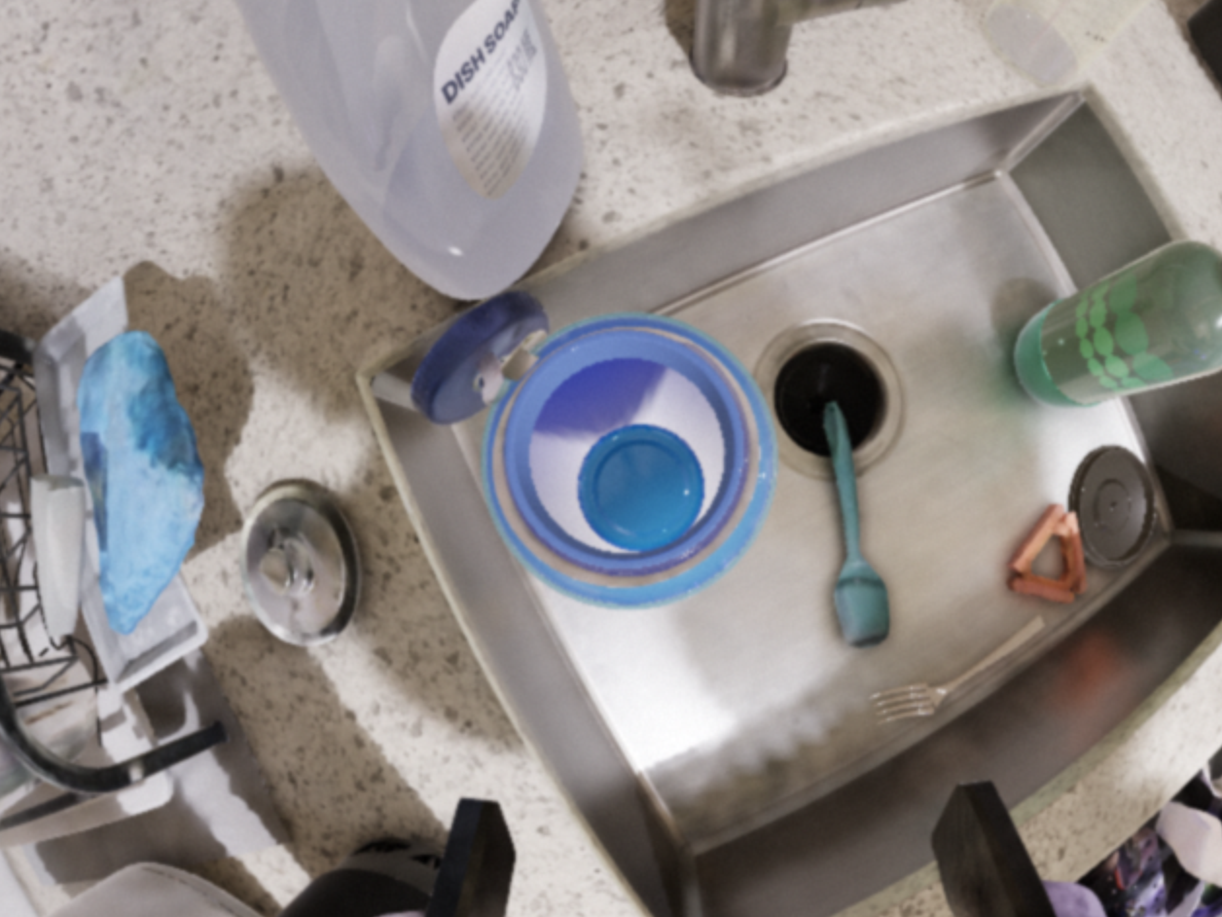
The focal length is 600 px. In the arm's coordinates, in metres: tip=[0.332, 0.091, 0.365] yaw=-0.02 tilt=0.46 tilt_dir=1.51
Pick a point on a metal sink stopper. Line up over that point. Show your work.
Metal sink stopper: at (310, 548)
Where the gripper would land: (679, 585)
Error right in the image ≈ -0.186 m
Error up in the image ≈ 0.032 m
Image right, in the arm's axes = (cos(yaw), sin(yaw)) = (cos(-0.02), sin(-0.02)) = (1.000, -0.020)
Image up, in the arm's axes = (-sin(yaw), cos(yaw)) = (0.020, 1.000)
Move = error right · image right + error up · image up = -0.186 · (1.000, -0.020) + 0.032 · (0.020, 1.000) = (-0.185, 0.036) m
New position = tip + move = (0.332, 0.091) + (-0.185, 0.036) = (0.147, 0.127) m
Length of the move = √((-0.185)² + 0.036²) = 0.188 m
Lined up before the move (within 0.02 m)? 0.188 ≥ 0.02, so no
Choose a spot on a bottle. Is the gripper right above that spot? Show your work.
Bottle: at (1166, 333)
Where the gripper would land: (679, 585)
Error right in the image ≈ 0.277 m
Error up in the image ≈ 0.149 m
Image right, in the arm's axes = (cos(yaw), sin(yaw)) = (cos(-0.02), sin(-0.02)) = (1.000, -0.020)
Image up, in the arm's axes = (-sin(yaw), cos(yaw)) = (0.020, 1.000)
Move = error right · image right + error up · image up = 0.277 · (1.000, -0.020) + 0.149 · (0.020, 1.000) = (0.280, 0.143) m
New position = tip + move = (0.332, 0.091) + (0.280, 0.143) = (0.612, 0.234) m
Length of the move = √(0.280² + 0.143²) = 0.314 m
Lined up (within 0.02 m)? 0.314 ≥ 0.02, so no
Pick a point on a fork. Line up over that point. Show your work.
Fork: at (934, 696)
Where the gripper would land: (679, 585)
Error right in the image ≈ 0.199 m
Error up in the image ≈ -0.095 m
Image right, in the arm's axes = (cos(yaw), sin(yaw)) = (cos(-0.02), sin(-0.02)) = (1.000, -0.020)
Image up, in the arm's axes = (-sin(yaw), cos(yaw)) = (0.020, 1.000)
Move = error right · image right + error up · image up = 0.199 · (1.000, -0.020) + (-0.095) · (0.020, 1.000) = (0.197, -0.099) m
New position = tip + move = (0.332, 0.091) + (0.197, -0.099) = (0.529, -0.008) m
Length of the move = √(0.197² + (-0.099)²) = 0.220 m
Lined up before the move (within 0.02 m)? 0.220 ≥ 0.02, so no
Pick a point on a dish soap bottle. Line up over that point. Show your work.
Dish soap bottle: at (467, 63)
Where the gripper would land: (679, 585)
Error right in the image ≈ -0.074 m
Error up in the image ≈ 0.187 m
Image right, in the arm's axes = (cos(yaw), sin(yaw)) = (cos(-0.02), sin(-0.02)) = (1.000, -0.020)
Image up, in the arm's axes = (-sin(yaw), cos(yaw)) = (0.020, 1.000)
Move = error right · image right + error up · image up = -0.074 · (1.000, -0.020) + 0.187 · (0.020, 1.000) = (-0.070, 0.188) m
New position = tip + move = (0.332, 0.091) + (-0.070, 0.188) = (0.262, 0.279) m
Length of the move = √((-0.070)² + 0.188²) = 0.201 m
Lined up before the move (within 0.02 m)? 0.201 ≥ 0.02, so no
